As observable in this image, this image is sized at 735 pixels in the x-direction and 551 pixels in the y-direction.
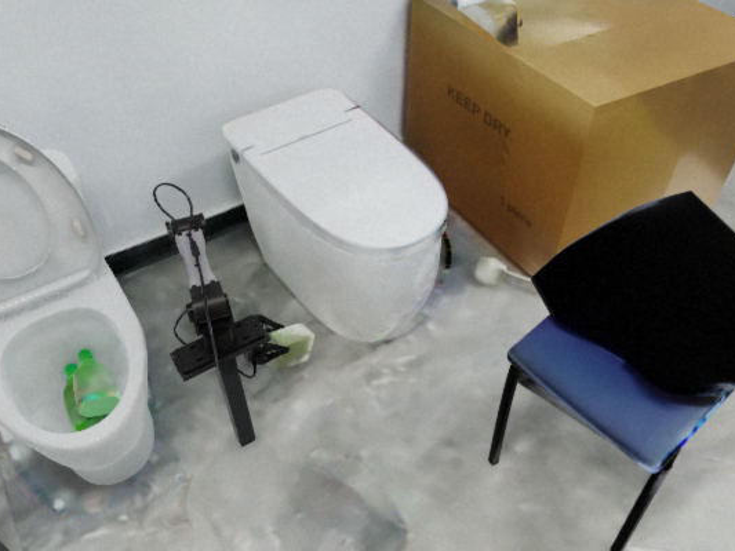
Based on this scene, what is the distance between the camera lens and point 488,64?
1.927 metres

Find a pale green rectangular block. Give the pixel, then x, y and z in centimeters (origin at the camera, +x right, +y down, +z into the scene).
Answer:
(294, 335), at (-20.0, 16.4, 180.6)

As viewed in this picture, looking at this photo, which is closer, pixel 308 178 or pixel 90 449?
pixel 90 449

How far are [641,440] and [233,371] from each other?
2.907 feet

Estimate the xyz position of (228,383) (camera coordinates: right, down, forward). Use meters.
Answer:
(-0.326, 0.254, 1.546)

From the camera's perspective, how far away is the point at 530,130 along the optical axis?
1892 mm

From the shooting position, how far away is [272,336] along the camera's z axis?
5.849 ft

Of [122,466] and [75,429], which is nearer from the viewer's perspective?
[75,429]

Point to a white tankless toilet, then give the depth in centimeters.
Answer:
[344, 233], 161.9 centimeters

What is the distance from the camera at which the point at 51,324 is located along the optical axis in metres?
1.588

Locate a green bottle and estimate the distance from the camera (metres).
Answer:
[101,387], 1.501 metres

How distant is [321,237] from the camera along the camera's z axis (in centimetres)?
166.8

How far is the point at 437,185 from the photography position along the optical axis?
1.750 metres

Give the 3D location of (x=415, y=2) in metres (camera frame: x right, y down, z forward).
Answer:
(0.155, -0.877, 2.111)

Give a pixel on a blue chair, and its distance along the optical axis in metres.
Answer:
(601, 390), 1.369 metres

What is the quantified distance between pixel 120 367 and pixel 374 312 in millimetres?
659

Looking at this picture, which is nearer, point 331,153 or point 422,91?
point 331,153

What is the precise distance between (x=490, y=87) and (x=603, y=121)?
0.397m

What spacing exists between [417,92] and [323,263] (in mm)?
907

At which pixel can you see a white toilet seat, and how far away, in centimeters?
[51, 183], 147.9 centimeters

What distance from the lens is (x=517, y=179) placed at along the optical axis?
2039 mm

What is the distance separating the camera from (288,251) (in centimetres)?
188.9
